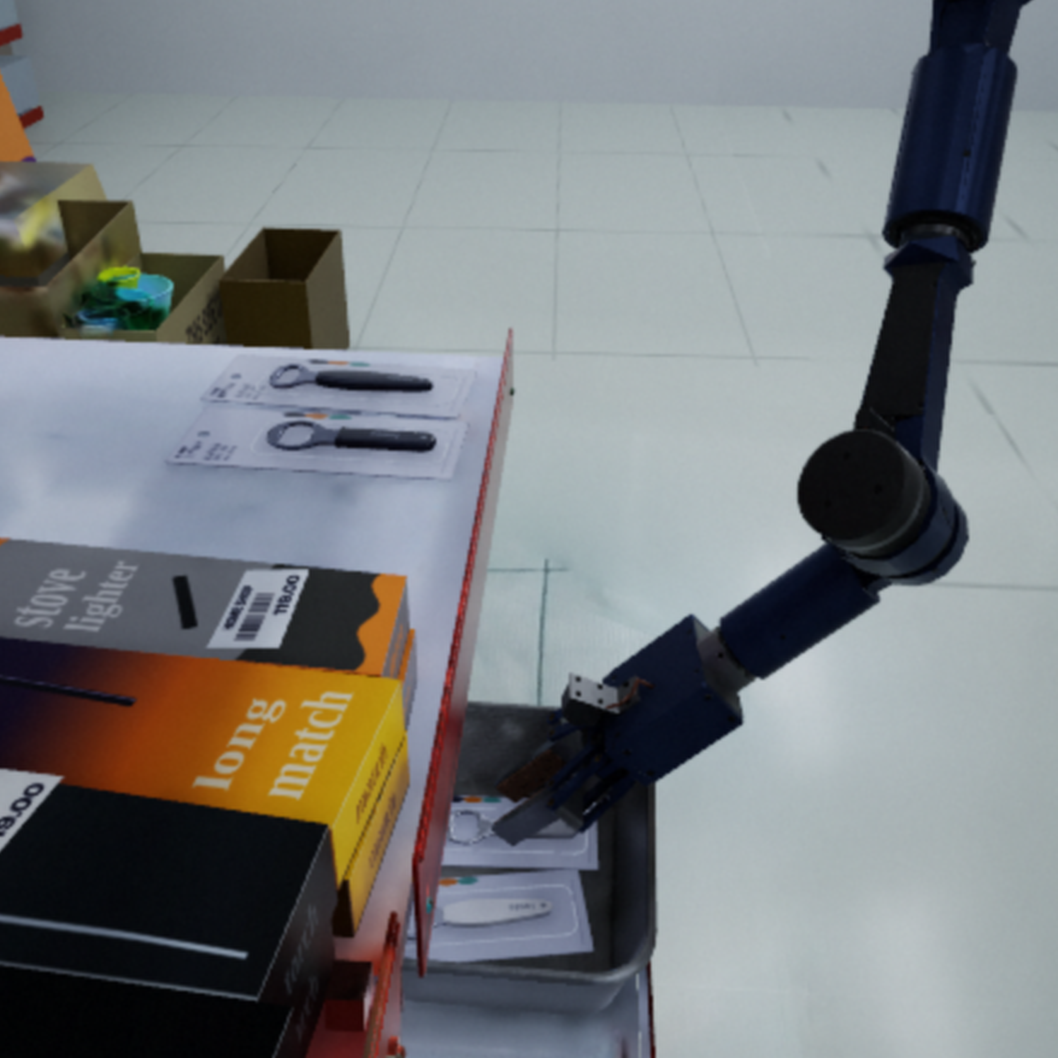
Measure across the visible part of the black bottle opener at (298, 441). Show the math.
Actual span ≈ 16.2 cm
Edge pixels: (183, 435), (460, 451)
Apparent span = √((460 − 183)² + (451 − 435)²) = 277 px
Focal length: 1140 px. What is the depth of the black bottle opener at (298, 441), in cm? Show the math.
Distance from the camera = focal length × actual span ÷ apparent span = 1140 × 16.2 ÷ 277 = 66.7 cm
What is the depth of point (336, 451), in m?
0.644
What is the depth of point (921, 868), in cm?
162.8
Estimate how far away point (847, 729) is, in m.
1.873
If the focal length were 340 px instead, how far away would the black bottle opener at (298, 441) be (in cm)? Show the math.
Distance from the camera = focal length × actual span ÷ apparent span = 340 × 16.2 ÷ 277 = 19.9 cm
